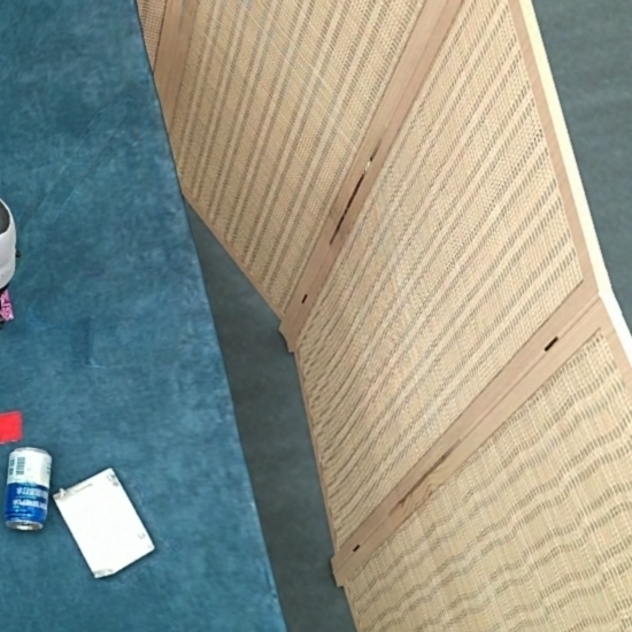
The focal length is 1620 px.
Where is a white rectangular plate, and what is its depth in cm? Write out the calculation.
Position in the image: (94, 509)
Edge pixels: (82, 481), (126, 565)
Span in the image = sqrt((126 - 82)^2 + (565 - 481)^2) = 95 px
Actual span ≈ 14.8 cm
Distance = focal length * actual span / span in the image = 1620 * 14.8 / 95 = 252.4 cm
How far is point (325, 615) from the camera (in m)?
3.27
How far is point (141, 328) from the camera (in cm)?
263.7
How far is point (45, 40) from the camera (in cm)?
278.4
